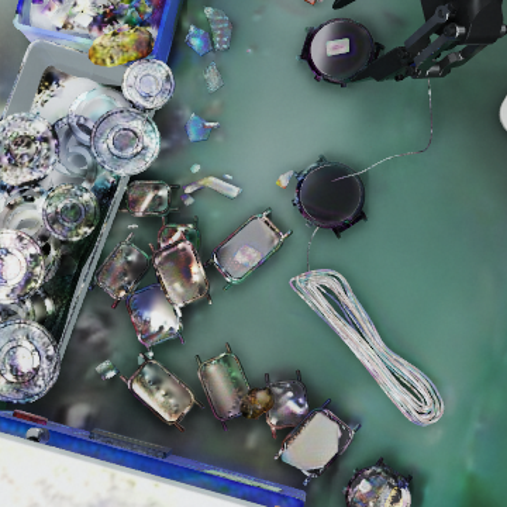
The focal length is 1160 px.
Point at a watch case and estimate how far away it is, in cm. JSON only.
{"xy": [317, 444], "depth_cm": 75.0}
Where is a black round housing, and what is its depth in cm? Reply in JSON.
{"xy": [331, 41], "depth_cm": 78.6}
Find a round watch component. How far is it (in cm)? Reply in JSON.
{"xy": [17, 140], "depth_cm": 79.1}
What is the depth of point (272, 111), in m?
0.799
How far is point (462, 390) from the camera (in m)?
0.752
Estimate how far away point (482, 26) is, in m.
0.658
